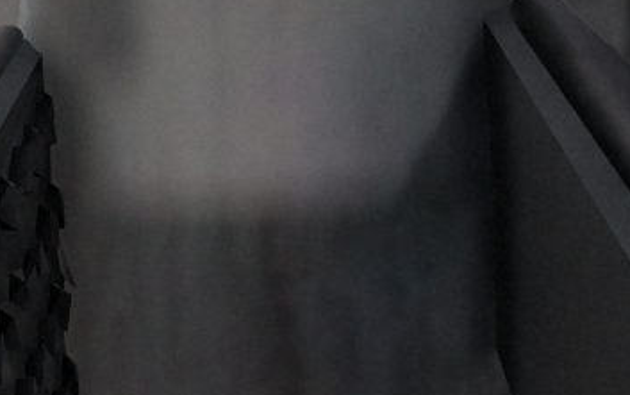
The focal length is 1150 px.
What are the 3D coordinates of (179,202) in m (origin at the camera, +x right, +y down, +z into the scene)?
(-0.009, 0.000, 0.074)

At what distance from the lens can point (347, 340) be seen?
0.248 ft

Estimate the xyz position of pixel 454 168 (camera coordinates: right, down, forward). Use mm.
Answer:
(10, -2, 80)

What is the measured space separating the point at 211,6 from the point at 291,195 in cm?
1.3

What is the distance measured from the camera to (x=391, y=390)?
0.08 m

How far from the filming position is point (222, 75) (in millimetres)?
73

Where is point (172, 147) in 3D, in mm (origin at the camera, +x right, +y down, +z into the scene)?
(-9, -3, 74)

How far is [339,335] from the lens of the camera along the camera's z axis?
0.247 ft

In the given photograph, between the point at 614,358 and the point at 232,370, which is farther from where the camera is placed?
the point at 232,370

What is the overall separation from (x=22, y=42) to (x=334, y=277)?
0.03 metres

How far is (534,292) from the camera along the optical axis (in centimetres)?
7.2

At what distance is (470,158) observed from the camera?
0.08 meters

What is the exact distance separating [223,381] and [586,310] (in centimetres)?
2.6

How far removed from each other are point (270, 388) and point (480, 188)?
22mm

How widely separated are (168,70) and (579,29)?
0.03 metres

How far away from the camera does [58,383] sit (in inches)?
3.15

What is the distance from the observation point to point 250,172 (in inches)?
2.89

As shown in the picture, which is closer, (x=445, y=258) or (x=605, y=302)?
(x=605, y=302)

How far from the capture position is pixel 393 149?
76mm
